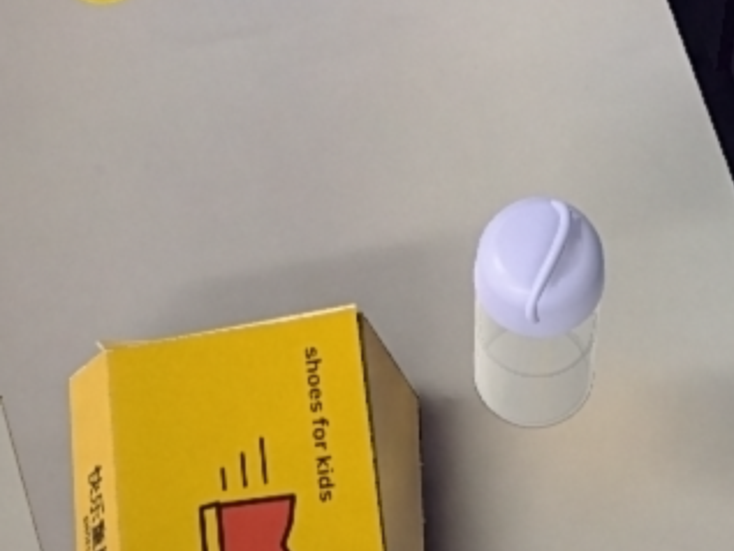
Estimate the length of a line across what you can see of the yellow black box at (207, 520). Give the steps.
Actual span ≈ 15.1 cm
Endpoints: (76, 527), (379, 513)
Span in the image = √((379 − 76)² + (527 − 513)²) = 303 px
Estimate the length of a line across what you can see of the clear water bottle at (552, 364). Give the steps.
Actual span ≈ 6.1 cm
Endpoints: (475, 358), (595, 368)
Span in the image = √((595 − 475)² + (368 − 358)²) = 120 px
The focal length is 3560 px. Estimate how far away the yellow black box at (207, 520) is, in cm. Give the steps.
Distance from the camera = focal length × actual span ÷ span in the image = 3560 × 15.1 ÷ 303 = 177.4 cm
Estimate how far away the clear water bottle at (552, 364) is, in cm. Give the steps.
Distance from the camera = focal length × actual span ÷ span in the image = 3560 × 6.1 ÷ 120 = 181.0 cm
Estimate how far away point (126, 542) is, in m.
1.71
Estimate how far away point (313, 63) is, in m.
1.93
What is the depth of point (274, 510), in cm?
172.1
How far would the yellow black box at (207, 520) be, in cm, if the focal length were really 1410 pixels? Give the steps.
Distance from the camera = focal length × actual span ÷ span in the image = 1410 × 15.1 ÷ 303 = 70.3 cm
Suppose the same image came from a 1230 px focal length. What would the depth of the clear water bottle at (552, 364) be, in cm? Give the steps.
Distance from the camera = focal length × actual span ÷ span in the image = 1230 × 6.1 ÷ 120 = 62.5 cm
